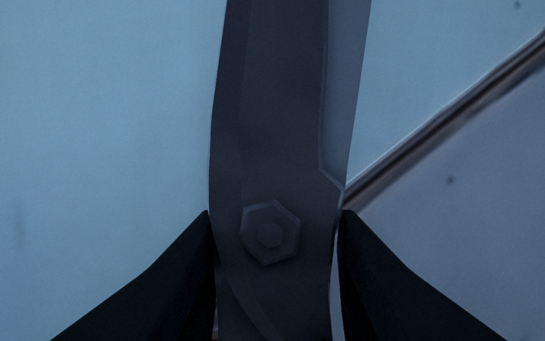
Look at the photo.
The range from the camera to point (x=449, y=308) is 7 centimeters.
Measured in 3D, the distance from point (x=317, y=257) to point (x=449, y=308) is 4 centimeters.
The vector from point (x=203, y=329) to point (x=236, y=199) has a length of 3 centimeters.
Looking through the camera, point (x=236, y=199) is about 10 centimeters away.
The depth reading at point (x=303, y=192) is 10 centimeters.
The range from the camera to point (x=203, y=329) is 10 centimeters.
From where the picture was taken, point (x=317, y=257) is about 10 centimeters away.
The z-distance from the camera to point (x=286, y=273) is 10 centimeters.
